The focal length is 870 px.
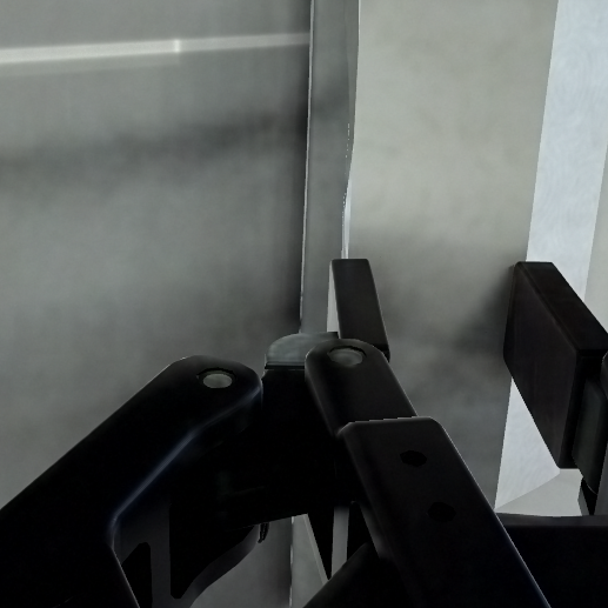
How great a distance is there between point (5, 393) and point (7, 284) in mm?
33

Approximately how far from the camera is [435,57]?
0.154 metres

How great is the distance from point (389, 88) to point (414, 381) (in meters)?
0.059

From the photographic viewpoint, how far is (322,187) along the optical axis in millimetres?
285

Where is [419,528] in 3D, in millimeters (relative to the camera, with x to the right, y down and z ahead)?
(11, 21, 85)

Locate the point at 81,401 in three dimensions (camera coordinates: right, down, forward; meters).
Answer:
(-0.068, 0.030, 0.265)

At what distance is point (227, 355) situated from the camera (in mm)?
298

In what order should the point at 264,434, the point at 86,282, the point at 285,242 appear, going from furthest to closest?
1. the point at 285,242
2. the point at 86,282
3. the point at 264,434

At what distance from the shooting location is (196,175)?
265 millimetres

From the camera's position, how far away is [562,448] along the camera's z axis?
14.0cm

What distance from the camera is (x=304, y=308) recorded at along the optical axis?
30.5 centimetres

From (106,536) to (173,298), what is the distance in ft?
0.620

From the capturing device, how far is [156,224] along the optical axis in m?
0.261

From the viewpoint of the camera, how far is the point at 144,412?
0.357 feet

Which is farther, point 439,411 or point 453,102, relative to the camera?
point 439,411

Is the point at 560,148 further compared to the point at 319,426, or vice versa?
the point at 560,148

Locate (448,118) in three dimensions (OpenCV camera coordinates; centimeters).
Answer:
(2.6, -3.4, 15.8)

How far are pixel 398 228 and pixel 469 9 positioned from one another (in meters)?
0.041

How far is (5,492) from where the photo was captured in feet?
0.849

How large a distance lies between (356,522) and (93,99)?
0.167m

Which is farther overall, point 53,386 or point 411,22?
point 53,386

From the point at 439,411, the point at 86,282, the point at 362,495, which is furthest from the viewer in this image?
the point at 86,282

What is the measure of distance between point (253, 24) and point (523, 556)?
20.4cm
